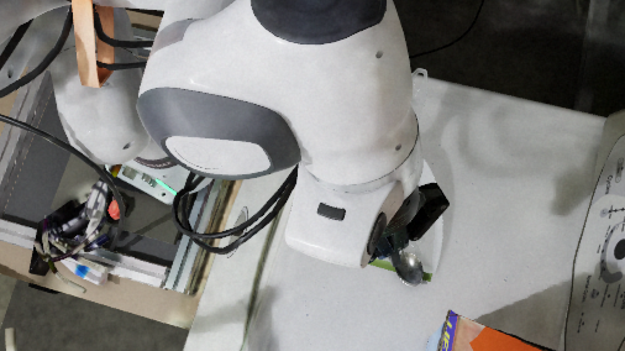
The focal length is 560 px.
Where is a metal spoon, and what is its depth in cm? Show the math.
Pixel: (414, 268)
Opposite edges: (405, 284), (414, 254)
Span in pixels = sqrt((414 - 405)^2 + (284 - 254)^2) = 31 px
Physical span ≈ 4.9 cm
Depth = focal length * physical span / span in pixels = 560 * 4.9 / 31 = 88.5 cm
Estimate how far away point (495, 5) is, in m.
1.983
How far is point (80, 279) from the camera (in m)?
1.081
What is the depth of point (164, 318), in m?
1.049
